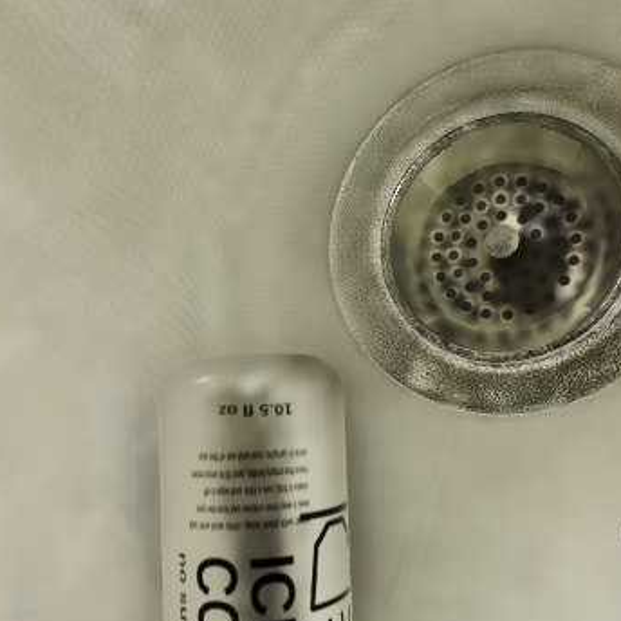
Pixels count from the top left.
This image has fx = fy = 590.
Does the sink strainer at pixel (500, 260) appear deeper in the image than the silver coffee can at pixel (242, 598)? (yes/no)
Yes.

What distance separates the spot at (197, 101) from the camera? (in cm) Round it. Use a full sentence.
From the lens, the spot at (197, 101) is about 20 centimetres away.

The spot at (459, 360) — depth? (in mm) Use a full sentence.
Measured from the camera, the spot at (459, 360) is 195 millimetres away.

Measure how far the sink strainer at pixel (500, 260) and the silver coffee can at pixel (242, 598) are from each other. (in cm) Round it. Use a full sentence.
The direct distance between the sink strainer at pixel (500, 260) and the silver coffee can at pixel (242, 598) works out to 14 centimetres.

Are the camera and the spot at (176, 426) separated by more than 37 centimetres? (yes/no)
No.

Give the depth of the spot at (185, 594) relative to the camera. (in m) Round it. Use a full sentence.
The estimated depth of the spot at (185, 594) from the camera is 0.15 metres.

